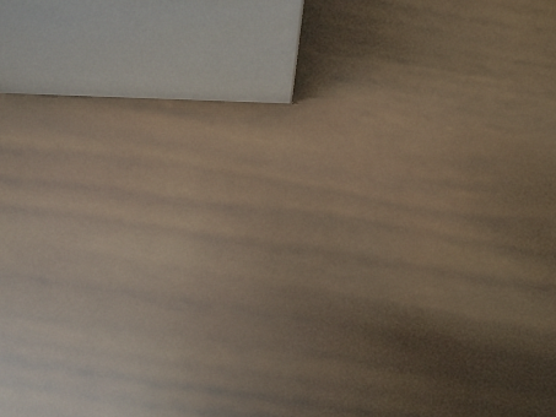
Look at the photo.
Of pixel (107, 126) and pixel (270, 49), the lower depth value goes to pixel (270, 49).
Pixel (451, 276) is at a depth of 15.8cm.
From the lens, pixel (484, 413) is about 15.3cm away.
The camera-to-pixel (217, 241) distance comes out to 15.9cm.
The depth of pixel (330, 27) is 16.8cm.
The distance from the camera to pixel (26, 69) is 14.8cm.
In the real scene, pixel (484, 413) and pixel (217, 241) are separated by 6.9cm, point to point.
